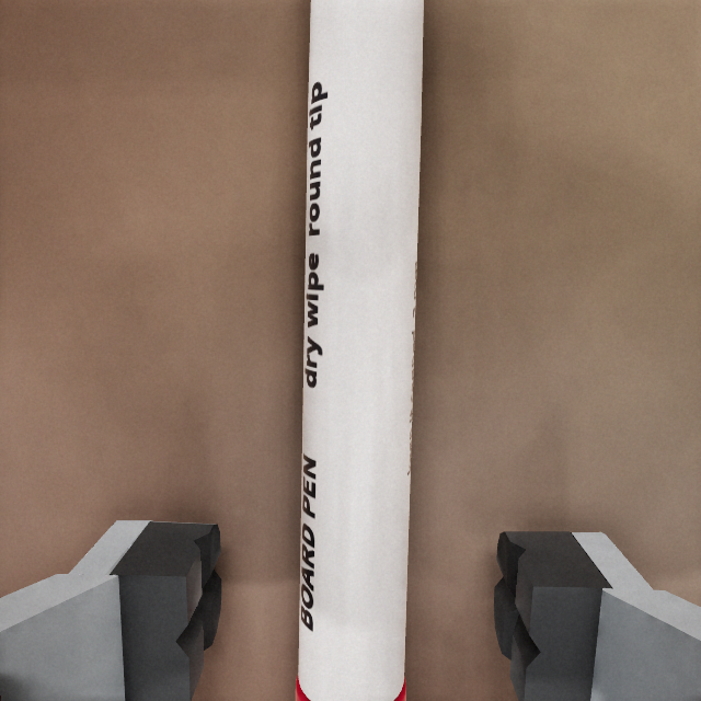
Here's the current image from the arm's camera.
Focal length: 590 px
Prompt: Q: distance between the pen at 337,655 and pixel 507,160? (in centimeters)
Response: 7.4 centimetres

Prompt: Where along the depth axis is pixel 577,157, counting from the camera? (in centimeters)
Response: 8.6 centimetres

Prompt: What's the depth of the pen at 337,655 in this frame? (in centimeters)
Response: 7.9 centimetres

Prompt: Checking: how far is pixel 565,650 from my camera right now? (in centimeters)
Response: 7.2 centimetres

